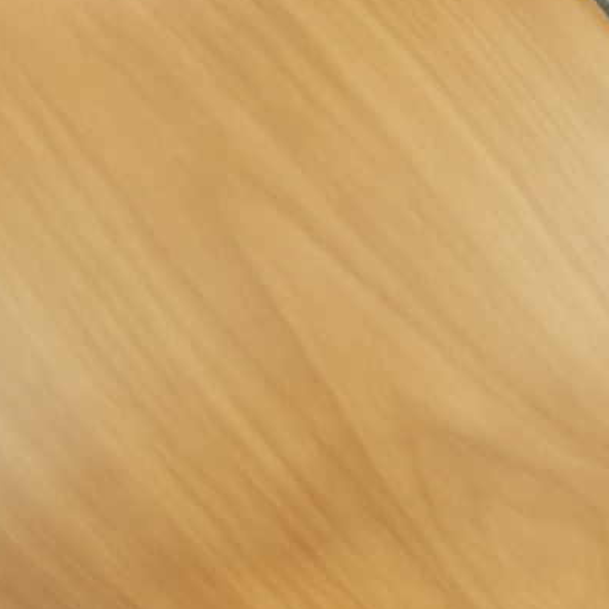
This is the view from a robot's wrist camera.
> How far does the spot at pixel <292, 574> lie from the point of view of this shot? Measure in mm.
148 millimeters.
> Give me the range from the camera to the spot at pixel <354, 339>. Measure in mm.
141 millimeters.
> How far is the spot at pixel <563, 497> from the spot at pixel <354, 339>? Measure in mm.
78 millimeters.
